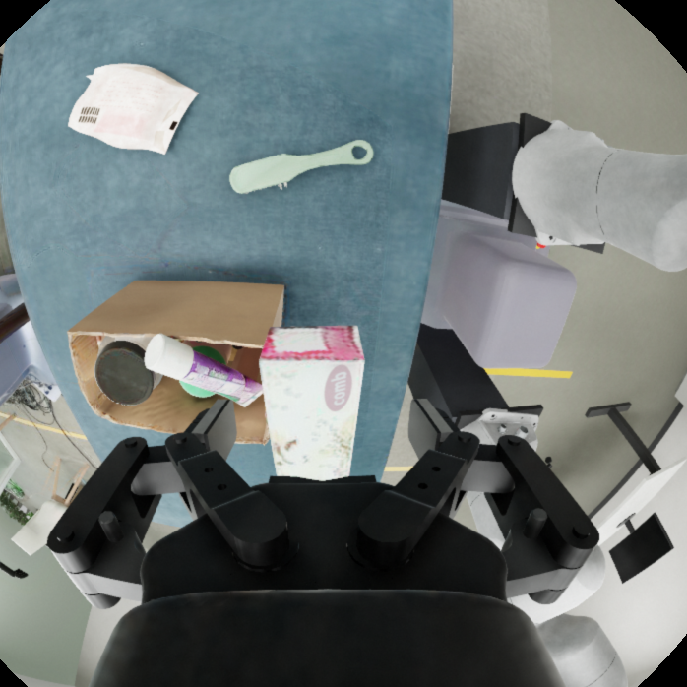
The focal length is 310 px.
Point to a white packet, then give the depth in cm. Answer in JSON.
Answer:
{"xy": [108, 105], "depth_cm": 21.7}

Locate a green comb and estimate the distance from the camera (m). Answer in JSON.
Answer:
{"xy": [258, 173], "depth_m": 0.305}

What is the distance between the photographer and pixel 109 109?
0.22 m

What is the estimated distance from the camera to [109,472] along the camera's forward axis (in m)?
0.07

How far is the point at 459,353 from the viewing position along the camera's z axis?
0.74 meters

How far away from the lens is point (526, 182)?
30.9 centimetres

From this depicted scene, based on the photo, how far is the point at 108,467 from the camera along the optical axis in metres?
0.07

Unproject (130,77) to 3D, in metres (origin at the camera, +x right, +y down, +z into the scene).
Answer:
(-0.245, -0.318, 0.207)

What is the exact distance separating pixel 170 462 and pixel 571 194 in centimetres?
39.7

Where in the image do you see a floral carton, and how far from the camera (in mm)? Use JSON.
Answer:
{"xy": [301, 405], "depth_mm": 188}

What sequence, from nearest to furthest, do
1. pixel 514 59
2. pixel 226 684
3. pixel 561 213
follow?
pixel 226 684, pixel 561 213, pixel 514 59

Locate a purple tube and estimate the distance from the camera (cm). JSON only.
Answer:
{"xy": [245, 393], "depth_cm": 33.7}

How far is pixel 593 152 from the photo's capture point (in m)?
0.21

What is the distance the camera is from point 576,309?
1.31 m

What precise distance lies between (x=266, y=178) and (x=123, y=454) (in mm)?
319

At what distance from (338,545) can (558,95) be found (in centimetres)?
157.2

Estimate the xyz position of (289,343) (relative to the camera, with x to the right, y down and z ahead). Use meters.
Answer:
(-0.032, 0.000, 0.186)

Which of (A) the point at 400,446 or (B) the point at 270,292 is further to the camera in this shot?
(A) the point at 400,446

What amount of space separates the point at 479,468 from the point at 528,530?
0.04 metres

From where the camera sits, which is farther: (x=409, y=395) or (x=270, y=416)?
(x=409, y=395)

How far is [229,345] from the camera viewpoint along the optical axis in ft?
1.40
